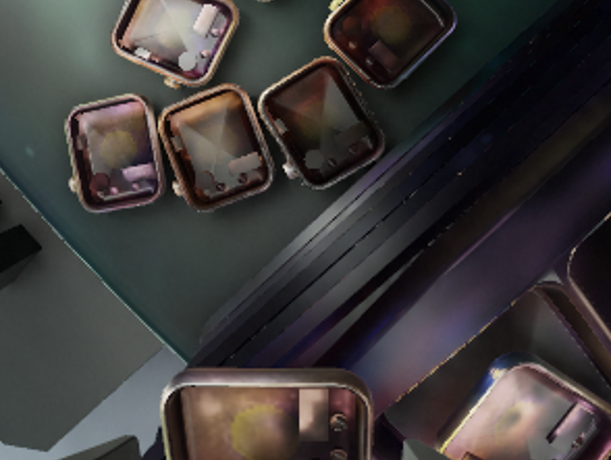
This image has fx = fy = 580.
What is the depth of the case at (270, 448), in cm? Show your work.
Actual size ≈ 4.5 cm
Endpoints: (164, 448), (372, 448)
Size in the image = 372 - 164 = 208 px
Depth = focal length * actual size / size in the image = 580 * 4.5 / 208 = 12.5 cm
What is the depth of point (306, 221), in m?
0.24
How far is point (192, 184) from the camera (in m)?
0.23
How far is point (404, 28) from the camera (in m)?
0.22
